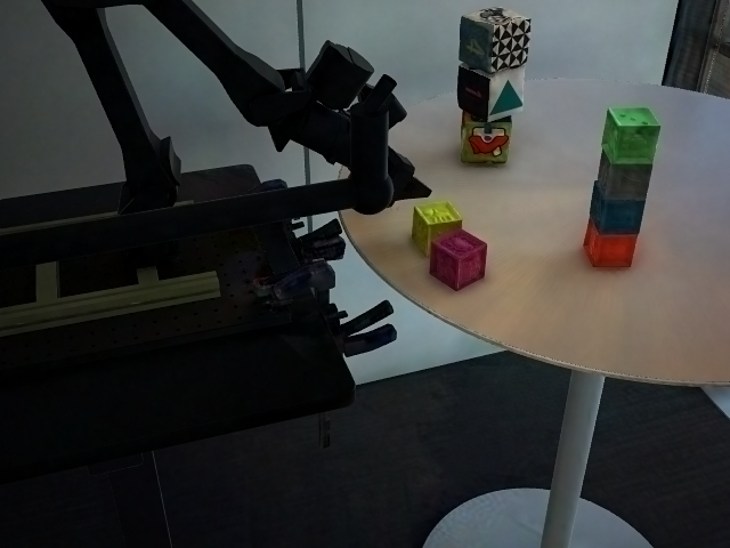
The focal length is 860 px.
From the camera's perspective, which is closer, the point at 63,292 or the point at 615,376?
the point at 615,376

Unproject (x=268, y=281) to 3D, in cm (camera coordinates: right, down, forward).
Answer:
(-12.6, 1.0, 111.5)

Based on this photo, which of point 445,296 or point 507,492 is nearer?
point 445,296

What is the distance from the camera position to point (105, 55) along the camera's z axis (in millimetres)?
968

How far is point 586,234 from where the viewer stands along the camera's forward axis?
1.211m

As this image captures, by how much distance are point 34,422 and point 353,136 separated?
1.789 feet

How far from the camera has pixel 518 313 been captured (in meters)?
1.098

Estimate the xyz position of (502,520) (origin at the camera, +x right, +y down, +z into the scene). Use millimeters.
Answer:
(343, 614, 2136)

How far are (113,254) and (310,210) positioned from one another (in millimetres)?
654

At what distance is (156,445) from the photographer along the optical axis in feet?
3.051

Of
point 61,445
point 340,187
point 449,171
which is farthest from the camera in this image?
point 449,171

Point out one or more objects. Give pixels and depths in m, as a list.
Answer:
- dark blue block [606,216]: 1.136 m
- patterned toy block [504,46]: 1.309 m
- grey block [616,176]: 1.101 m
- green block [631,128]: 1.056 m
- red orange block [609,246]: 1.166 m

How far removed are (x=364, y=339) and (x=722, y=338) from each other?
459mm

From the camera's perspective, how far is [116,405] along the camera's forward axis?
0.960m

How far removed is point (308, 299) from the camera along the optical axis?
112.7 cm

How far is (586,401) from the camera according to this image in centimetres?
158.9

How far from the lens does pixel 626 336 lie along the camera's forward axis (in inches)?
41.73

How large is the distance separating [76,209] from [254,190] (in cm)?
28.7
